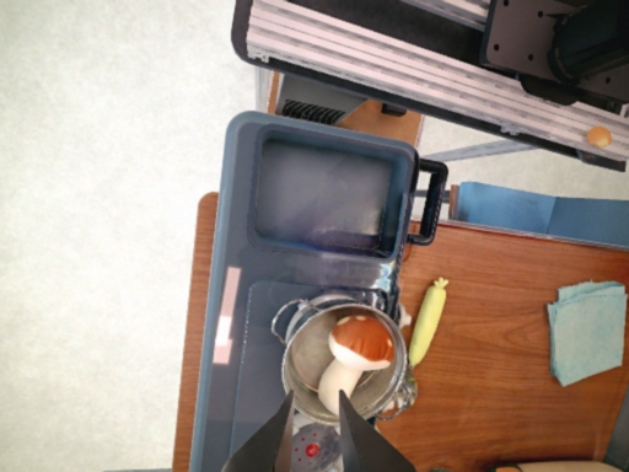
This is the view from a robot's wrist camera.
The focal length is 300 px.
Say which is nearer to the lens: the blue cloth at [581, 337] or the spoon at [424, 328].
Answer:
The spoon
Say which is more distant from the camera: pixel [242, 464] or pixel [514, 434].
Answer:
Pixel [514, 434]
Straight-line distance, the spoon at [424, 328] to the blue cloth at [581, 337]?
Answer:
22.4 centimetres
